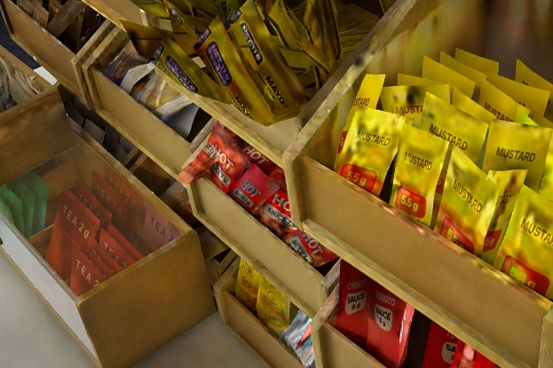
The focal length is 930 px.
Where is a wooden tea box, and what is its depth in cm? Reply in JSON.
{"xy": [67, 194], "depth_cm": 78.0}
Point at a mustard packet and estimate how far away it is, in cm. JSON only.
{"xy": [472, 186], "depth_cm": 41.1}
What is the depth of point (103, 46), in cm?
77.0
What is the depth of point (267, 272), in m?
0.641
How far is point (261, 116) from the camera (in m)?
0.476
